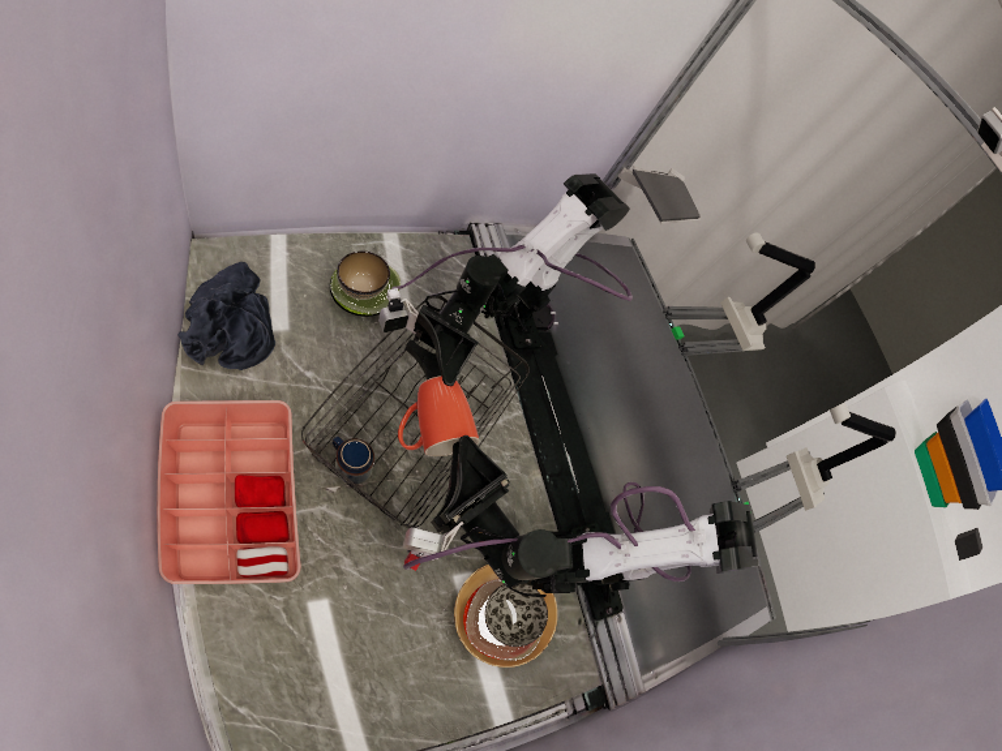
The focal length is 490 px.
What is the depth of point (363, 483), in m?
0.847
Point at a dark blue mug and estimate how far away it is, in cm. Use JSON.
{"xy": [358, 453], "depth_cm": 76.9}
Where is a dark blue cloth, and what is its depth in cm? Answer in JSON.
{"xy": [245, 314], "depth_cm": 86.0}
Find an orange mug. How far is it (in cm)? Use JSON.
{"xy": [436, 420], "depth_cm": 67.6}
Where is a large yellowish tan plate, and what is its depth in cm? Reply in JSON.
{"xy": [547, 635], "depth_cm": 81.2}
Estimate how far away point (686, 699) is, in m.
0.695
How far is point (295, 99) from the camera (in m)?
0.760
